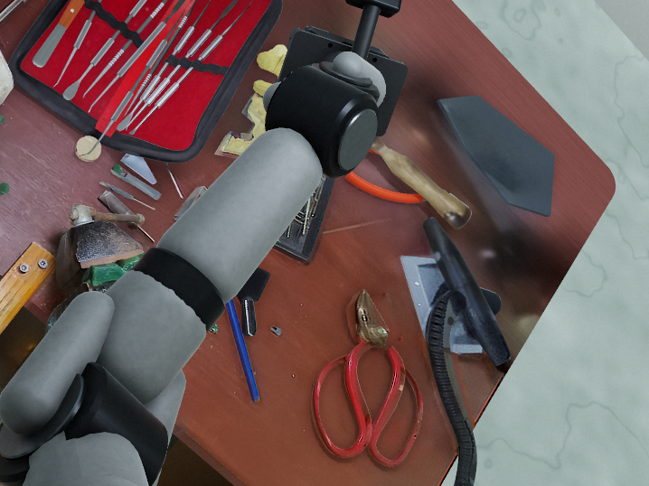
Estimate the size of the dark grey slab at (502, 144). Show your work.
Physical span ≈ 14.7 cm
Edge pixels: (465, 96), (551, 206)
Span in the image = √((551 - 465)² + (206 - 96)²) = 140 px
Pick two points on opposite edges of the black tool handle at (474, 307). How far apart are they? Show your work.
Physical span ≈ 15.8 cm
Edge pixels: (427, 218), (503, 362)
Span in the image = √((503 - 427)² + (362 - 218)²) = 163 px
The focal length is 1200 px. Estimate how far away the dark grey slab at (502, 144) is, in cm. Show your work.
Distance from the camera = focal length · physical span / span in the image = 1200 · 14.7 / 140 = 126.0 cm
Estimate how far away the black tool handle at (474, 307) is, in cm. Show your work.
Distance from the camera = focal length · physical span / span in the image = 1200 · 15.8 / 163 = 116.3 cm
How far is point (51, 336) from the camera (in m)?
0.71
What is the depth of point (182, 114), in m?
1.02
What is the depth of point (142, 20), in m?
1.06
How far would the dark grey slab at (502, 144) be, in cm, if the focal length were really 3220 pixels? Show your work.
Distance from the camera = focal length · physical span / span in the image = 3220 · 14.7 / 140 = 338.1 cm
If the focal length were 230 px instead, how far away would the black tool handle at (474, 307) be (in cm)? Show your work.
Distance from the camera = focal length · physical span / span in the image = 230 · 15.8 / 163 = 22.3 cm
